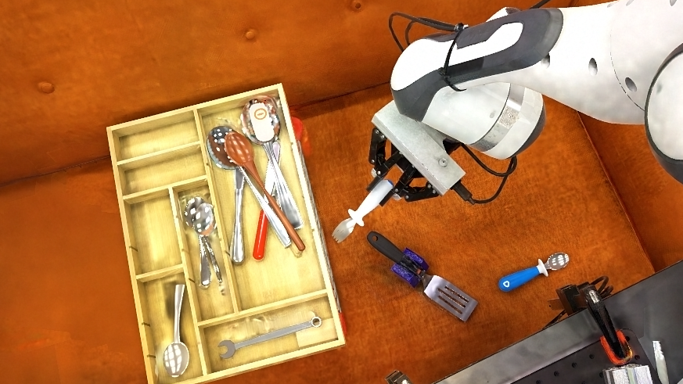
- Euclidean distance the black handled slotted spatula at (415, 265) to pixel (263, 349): 1 ft.
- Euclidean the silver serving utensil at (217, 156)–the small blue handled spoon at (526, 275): 2 ft.
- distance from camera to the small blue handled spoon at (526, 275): 4 ft.
